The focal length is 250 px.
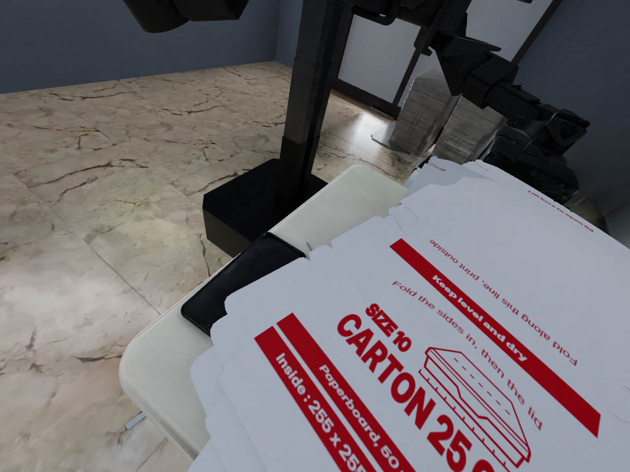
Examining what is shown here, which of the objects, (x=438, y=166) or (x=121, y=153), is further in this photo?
(x=121, y=153)

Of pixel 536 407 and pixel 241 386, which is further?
pixel 536 407

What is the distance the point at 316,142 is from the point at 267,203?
1.190ft

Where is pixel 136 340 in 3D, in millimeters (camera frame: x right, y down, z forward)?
(-193, 114, 269)

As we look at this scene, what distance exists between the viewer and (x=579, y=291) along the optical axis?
34.3 cm

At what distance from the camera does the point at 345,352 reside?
0.22 meters

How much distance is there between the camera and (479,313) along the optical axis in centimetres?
28.7

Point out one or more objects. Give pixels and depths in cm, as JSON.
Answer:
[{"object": "flat cardboard carton", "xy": [236, 443], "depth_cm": 16.7}]

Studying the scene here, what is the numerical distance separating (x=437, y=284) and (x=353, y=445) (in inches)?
7.73

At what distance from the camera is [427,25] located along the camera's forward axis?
1.016 ft

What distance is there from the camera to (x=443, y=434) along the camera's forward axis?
0.20m

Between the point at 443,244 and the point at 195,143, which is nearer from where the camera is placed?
the point at 443,244

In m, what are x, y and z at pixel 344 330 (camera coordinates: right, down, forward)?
(0.028, 0.091, 0.238)

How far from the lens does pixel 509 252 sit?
366mm

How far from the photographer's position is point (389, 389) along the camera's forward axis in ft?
0.69

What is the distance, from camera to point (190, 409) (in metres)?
0.24

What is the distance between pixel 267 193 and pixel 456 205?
0.94 metres

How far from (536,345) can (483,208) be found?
0.753 ft
